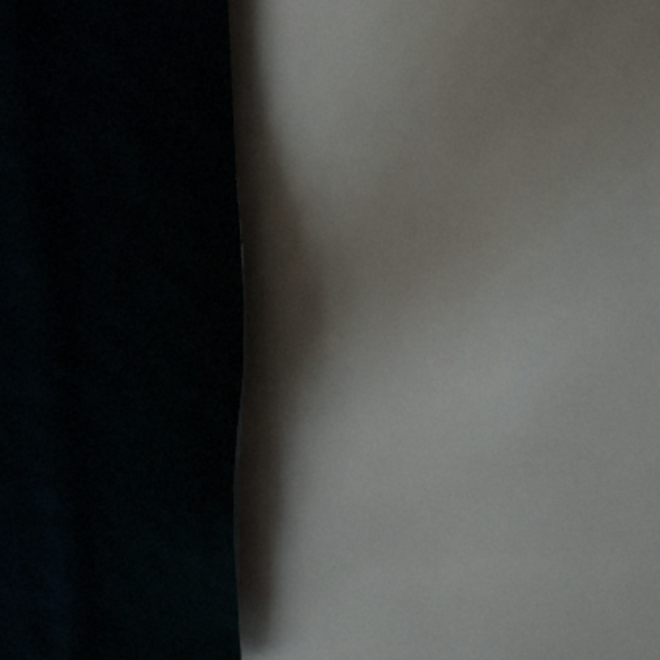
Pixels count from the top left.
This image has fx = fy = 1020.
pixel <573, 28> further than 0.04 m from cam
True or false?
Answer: True
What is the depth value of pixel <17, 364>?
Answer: 0.10 m
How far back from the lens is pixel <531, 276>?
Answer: 0.11 m
